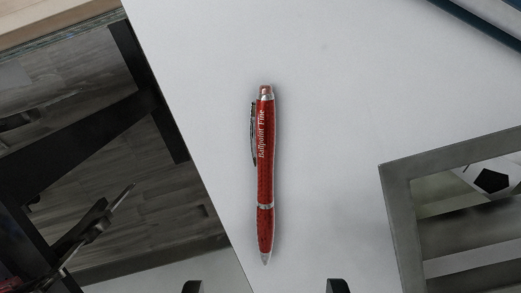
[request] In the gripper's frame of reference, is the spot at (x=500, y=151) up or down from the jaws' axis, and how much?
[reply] Up: 2.2 cm.
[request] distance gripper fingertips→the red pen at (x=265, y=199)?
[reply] ~6.5 cm.
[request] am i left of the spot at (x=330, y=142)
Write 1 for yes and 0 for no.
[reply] 1
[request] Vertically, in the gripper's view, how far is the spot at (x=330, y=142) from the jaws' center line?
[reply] Up: 2.8 cm.
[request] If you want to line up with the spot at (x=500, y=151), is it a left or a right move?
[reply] Right.
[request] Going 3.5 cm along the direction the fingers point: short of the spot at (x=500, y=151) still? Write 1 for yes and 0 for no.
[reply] 1
